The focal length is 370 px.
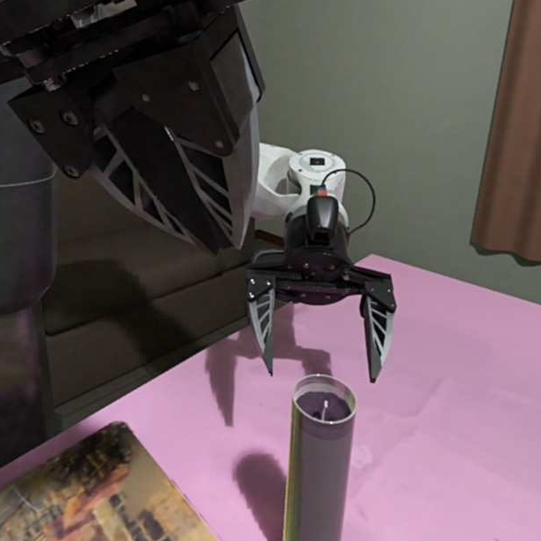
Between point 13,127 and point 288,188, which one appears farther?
point 288,188

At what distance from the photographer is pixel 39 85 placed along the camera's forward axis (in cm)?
10.4

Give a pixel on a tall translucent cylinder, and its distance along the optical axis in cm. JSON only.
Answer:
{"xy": [320, 451], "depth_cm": 25.7}

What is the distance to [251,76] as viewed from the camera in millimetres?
109

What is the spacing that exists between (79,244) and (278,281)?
1568 mm

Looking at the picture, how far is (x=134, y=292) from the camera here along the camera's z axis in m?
1.44

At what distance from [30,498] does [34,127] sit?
36.7 cm

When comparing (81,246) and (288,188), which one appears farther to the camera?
(81,246)

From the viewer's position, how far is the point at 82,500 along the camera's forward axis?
14.01 inches

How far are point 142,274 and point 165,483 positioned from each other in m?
1.17

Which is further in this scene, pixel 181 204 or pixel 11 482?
pixel 11 482

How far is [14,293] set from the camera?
1.212 ft

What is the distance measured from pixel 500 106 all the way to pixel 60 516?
2.04 metres

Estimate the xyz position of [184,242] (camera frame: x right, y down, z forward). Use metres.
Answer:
(-0.423, -0.161, 1.757)

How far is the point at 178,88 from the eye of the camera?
85 mm

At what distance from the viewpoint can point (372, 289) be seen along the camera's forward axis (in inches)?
14.29

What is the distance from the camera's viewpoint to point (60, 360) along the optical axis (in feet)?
4.41

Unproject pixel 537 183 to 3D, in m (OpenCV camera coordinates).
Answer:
(1.174, -0.409, 1.640)
